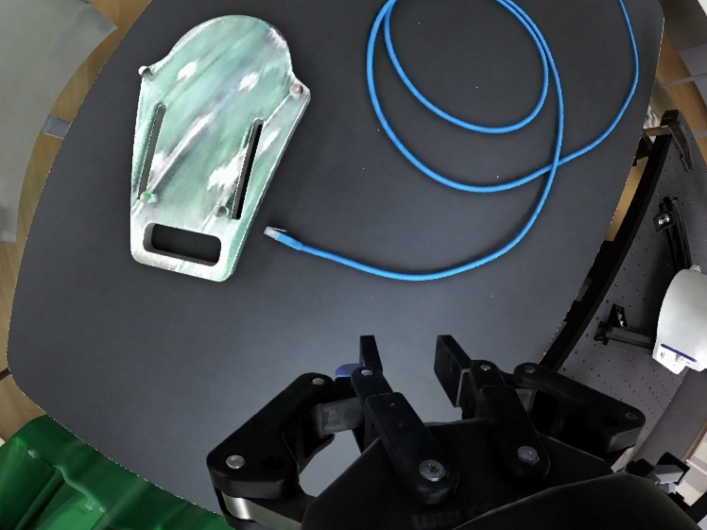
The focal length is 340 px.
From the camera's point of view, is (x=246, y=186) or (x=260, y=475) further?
(x=246, y=186)

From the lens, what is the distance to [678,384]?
0.488m

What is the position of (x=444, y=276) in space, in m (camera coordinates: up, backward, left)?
(-0.013, -0.366, -0.101)

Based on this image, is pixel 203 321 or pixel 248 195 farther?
pixel 203 321

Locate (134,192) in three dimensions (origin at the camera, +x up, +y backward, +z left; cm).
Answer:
(7.5, -29.2, 22.5)

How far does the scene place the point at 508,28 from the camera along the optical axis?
335mm

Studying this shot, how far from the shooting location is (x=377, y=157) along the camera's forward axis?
1.124ft

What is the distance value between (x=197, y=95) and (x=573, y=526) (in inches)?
14.84

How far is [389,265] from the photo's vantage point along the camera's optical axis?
0.363 m

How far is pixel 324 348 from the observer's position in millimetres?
368

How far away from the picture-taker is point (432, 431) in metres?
0.088

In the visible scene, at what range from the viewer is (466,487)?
0.065m

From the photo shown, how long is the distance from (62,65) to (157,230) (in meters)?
0.482

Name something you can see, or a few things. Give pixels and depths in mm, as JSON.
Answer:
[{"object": "blue cable", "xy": [404, 77], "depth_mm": 325}, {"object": "pale green slab", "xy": [184, 99], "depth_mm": 284}]

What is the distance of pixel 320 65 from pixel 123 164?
0.244 metres

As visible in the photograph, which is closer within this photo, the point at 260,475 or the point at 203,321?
the point at 260,475

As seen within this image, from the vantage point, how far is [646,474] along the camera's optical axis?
0.240 metres

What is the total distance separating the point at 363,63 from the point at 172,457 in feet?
1.810
